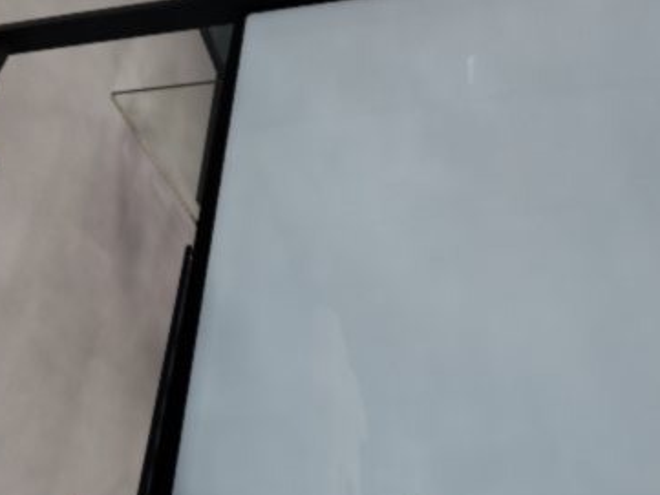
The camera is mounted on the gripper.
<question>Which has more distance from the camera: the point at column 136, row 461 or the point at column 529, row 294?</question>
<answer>point at column 136, row 461</answer>
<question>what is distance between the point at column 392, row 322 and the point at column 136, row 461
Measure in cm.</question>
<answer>159.6</answer>
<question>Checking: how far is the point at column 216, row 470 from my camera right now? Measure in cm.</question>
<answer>34.3</answer>
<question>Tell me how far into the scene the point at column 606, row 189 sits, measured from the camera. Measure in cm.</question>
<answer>41.5</answer>
